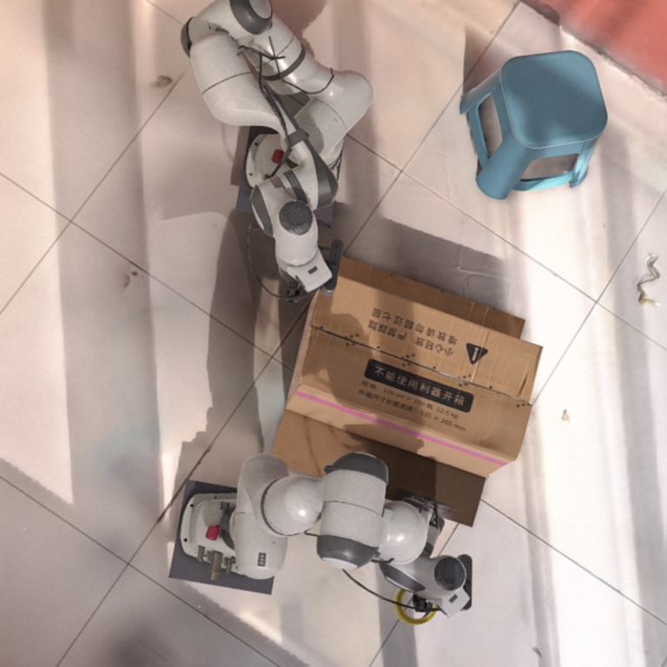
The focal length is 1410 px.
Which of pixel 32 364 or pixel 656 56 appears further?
pixel 656 56

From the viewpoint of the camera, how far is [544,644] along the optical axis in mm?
3378

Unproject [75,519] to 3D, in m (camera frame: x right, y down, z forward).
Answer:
(-0.603, 0.435, 3.290)

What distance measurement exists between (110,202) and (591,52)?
1351 millimetres

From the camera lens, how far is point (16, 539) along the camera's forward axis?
3.26 m

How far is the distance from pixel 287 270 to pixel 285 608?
866 mm

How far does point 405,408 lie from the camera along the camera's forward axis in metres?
3.19

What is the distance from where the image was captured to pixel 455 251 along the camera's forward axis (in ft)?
11.78

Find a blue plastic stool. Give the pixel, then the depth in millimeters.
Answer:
[538,103], 3426 millimeters

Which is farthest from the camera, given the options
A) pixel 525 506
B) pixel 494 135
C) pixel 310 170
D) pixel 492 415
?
pixel 494 135

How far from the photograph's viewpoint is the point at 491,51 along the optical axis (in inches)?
147.36

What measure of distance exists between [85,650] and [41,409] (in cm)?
57.3

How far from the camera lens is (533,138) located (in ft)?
11.15

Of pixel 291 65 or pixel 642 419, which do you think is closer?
pixel 291 65

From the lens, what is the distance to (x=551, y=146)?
341.4 centimetres

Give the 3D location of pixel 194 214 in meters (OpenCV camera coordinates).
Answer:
(-0.345, -0.296, 3.514)

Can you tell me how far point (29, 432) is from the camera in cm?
332.4

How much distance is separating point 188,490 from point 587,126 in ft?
4.27
